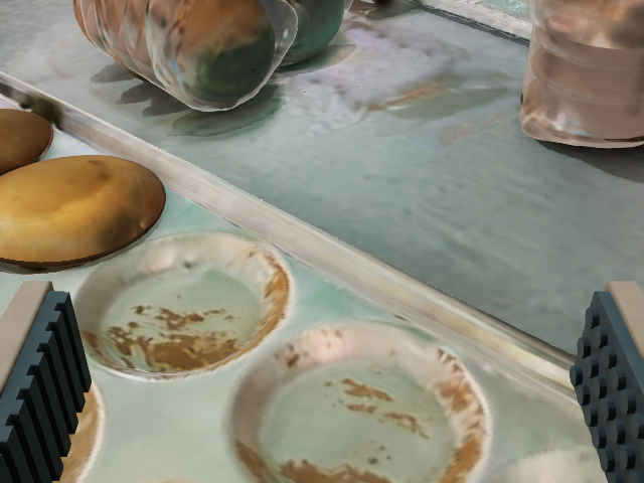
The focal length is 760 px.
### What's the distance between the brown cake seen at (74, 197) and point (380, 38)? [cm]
37.1 cm

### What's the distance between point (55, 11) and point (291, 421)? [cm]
57.8 cm

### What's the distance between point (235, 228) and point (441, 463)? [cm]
16.7 cm

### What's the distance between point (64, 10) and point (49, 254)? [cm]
45.1 cm

